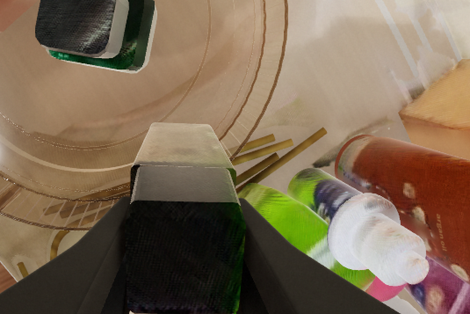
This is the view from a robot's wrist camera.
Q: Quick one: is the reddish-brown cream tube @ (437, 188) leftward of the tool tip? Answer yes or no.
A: No
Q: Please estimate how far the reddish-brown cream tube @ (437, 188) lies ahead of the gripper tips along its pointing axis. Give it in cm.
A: 4.3 cm
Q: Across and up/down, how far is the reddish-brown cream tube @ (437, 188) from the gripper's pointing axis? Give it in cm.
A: 11.9 cm to the right, then 3.3 cm down
